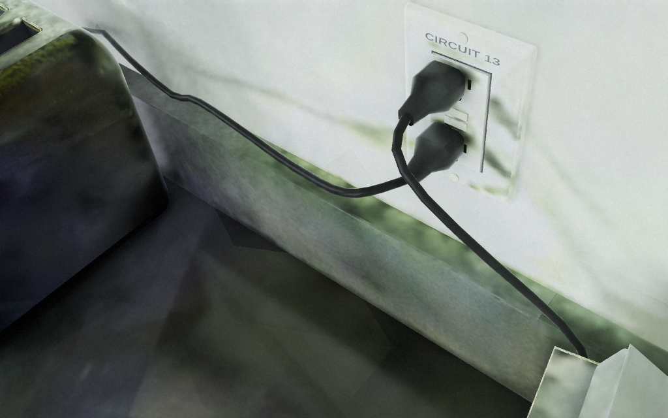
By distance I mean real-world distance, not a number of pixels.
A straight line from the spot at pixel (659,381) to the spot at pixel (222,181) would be 37.0 cm long.
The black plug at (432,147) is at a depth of 36.9 cm.
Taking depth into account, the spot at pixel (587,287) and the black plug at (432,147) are 12.6 cm apart.
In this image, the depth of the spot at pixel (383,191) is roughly 35.7 cm.
